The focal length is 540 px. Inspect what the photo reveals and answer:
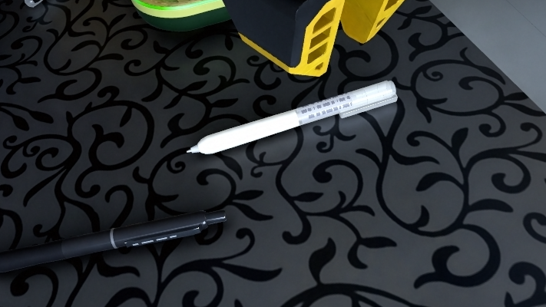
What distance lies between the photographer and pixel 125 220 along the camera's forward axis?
32.4 centimetres

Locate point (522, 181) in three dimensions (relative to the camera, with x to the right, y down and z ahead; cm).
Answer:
(13.9, 1.6, 29.9)

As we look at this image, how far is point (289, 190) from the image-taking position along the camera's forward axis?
12.58 inches

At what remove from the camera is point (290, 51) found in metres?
0.209

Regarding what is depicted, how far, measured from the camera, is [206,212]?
310mm

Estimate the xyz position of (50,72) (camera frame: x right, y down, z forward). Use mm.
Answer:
(-175, -64, 430)

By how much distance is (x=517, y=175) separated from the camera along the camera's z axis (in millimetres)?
302

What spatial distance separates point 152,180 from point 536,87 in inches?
31.16

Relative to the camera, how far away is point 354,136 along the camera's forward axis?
33.9 centimetres

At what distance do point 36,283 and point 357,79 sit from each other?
0.772ft

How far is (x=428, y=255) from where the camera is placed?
0.915ft

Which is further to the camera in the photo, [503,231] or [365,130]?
[365,130]

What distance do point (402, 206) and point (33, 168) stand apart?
0.787 feet

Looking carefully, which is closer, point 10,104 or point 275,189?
point 275,189

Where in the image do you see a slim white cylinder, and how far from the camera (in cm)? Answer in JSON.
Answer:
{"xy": [260, 129], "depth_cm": 34.1}

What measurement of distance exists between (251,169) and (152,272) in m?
0.084

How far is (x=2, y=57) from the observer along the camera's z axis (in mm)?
453

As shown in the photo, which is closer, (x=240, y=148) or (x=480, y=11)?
(x=240, y=148)
